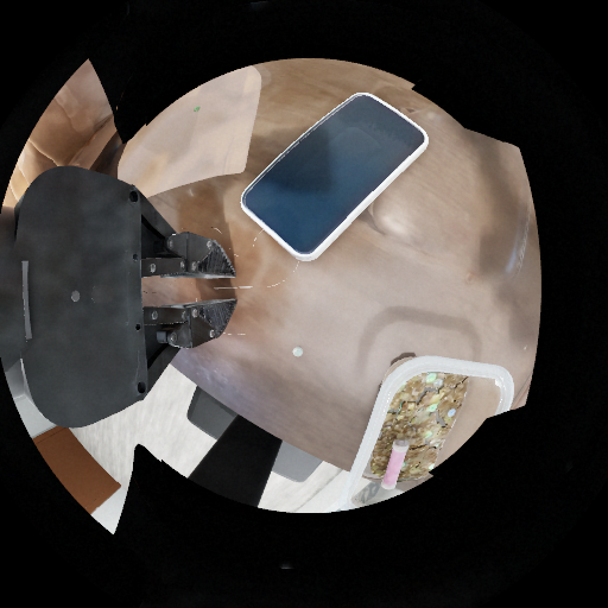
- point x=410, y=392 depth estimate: 17 centimeters
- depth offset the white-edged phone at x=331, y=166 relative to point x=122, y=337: 10 centimeters
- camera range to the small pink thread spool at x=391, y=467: 17 centimeters
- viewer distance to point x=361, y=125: 16 centimeters
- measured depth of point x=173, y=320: 11 centimeters
